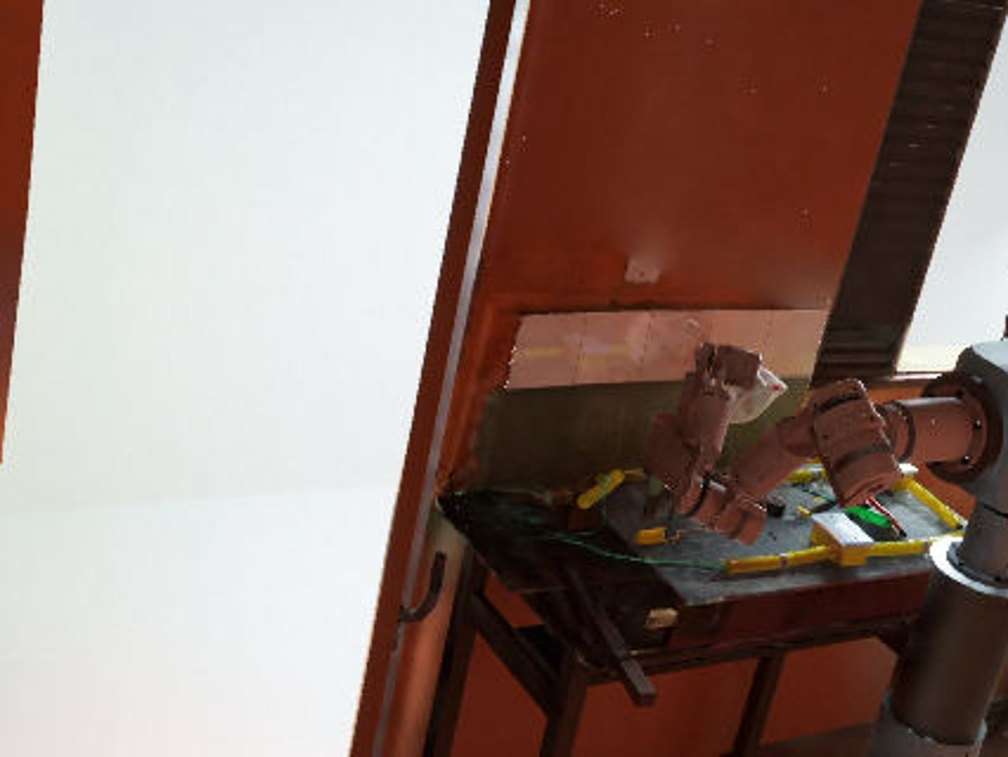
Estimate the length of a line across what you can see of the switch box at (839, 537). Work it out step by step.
Real size ≈ 12.5 cm
Opposite edges: (815, 513), (863, 561)
Size in the image = √((863 − 815)² + (561 − 513)²) = 68 px
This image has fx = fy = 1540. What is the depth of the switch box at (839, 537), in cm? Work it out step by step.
Distance from the camera = focal length × real size ÷ size in the image = 1540 × 12.5 ÷ 68 = 283.1 cm
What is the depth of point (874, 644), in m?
3.897
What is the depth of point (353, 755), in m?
2.247
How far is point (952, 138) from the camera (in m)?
3.275
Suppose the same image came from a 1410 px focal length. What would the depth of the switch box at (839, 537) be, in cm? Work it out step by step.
Distance from the camera = focal length × real size ÷ size in the image = 1410 × 12.5 ÷ 68 = 259.2 cm
